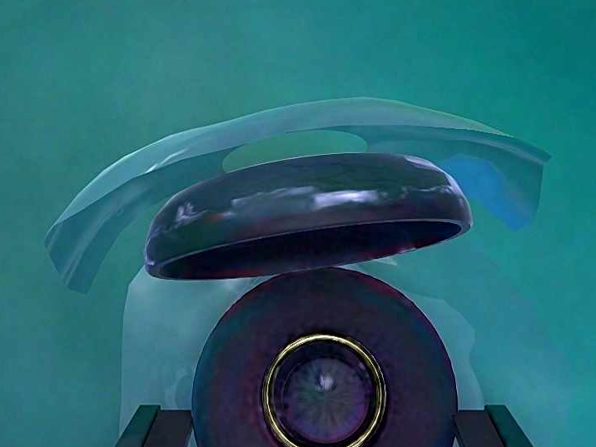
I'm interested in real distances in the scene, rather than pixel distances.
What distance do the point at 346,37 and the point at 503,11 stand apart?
0.051 meters

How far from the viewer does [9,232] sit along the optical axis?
0.171m

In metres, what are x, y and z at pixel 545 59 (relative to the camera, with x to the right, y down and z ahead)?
(0.078, -0.051, 0.184)

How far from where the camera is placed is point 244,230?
78 mm

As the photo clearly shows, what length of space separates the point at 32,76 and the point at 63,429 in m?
0.105

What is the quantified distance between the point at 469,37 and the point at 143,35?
0.103 m

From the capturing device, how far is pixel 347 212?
0.078 meters

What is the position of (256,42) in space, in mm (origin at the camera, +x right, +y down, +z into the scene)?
(-13, -57, 187)

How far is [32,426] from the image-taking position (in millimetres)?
157

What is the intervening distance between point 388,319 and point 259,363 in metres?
0.030

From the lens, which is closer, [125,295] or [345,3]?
[125,295]

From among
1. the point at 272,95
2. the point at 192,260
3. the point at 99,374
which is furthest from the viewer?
the point at 272,95

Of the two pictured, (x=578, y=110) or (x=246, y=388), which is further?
(x=578, y=110)

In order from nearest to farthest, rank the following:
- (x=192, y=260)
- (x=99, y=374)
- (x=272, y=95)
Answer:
(x=192, y=260), (x=99, y=374), (x=272, y=95)

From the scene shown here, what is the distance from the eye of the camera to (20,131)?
17.9 centimetres

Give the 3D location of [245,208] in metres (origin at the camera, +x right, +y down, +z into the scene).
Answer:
(-0.007, -0.002, 0.079)

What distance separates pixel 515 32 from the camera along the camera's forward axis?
7.36 inches

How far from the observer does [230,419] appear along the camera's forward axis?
123mm

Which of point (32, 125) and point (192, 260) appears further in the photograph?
point (32, 125)

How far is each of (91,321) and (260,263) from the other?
64 millimetres

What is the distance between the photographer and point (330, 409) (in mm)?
119

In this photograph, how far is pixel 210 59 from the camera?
185 millimetres

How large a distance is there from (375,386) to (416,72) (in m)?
0.104
